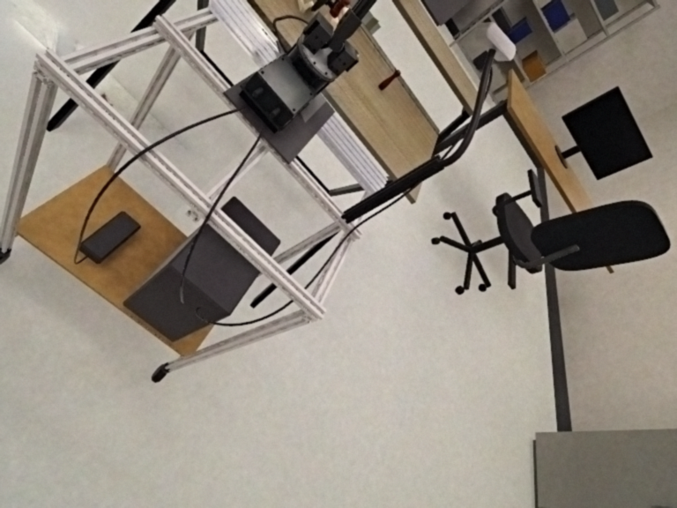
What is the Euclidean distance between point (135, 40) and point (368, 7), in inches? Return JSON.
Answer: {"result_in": 14.8}
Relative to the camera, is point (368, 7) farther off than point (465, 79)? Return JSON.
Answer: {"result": false}
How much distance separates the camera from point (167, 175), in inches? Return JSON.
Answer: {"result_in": 19.5}
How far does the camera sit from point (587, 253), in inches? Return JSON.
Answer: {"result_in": 80.5}
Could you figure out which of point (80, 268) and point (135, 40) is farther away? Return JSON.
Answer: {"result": "point (80, 268)"}
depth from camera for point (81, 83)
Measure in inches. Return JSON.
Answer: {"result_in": 18.0}
